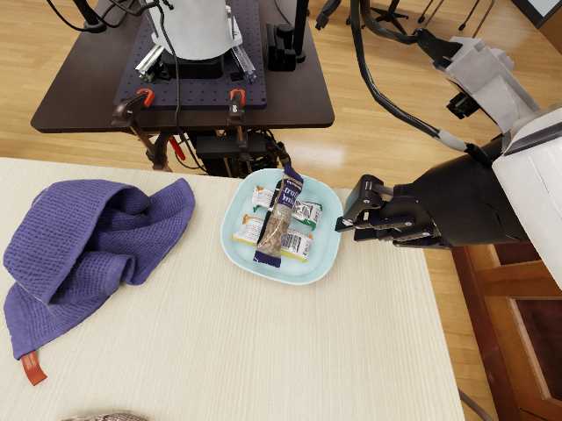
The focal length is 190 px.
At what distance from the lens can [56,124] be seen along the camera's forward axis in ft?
1.21

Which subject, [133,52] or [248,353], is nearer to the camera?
[248,353]

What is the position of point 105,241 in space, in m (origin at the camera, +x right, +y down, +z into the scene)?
(-0.235, 0.042, 0.260)

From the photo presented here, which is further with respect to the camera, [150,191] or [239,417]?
[150,191]

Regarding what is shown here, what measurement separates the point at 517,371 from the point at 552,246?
1.18m

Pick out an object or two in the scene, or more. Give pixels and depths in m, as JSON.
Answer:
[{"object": "purple-blue cloth", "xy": [82, 268], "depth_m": 0.240}, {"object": "white snack bar", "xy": [301, 210], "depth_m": 0.321}]

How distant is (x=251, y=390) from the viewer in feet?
0.80

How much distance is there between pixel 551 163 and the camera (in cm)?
7.0

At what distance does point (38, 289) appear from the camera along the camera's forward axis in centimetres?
21.1

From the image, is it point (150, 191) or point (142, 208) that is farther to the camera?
point (150, 191)

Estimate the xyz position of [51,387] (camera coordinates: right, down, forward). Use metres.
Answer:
(-0.277, 0.213, 0.234)

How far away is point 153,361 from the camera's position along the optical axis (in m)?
0.25

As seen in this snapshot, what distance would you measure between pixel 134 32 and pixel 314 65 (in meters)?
0.47

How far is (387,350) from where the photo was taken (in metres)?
0.27

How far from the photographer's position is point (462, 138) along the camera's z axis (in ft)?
4.87

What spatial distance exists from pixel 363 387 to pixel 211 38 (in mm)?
632

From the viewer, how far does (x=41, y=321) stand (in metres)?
0.26

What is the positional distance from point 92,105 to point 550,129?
616mm
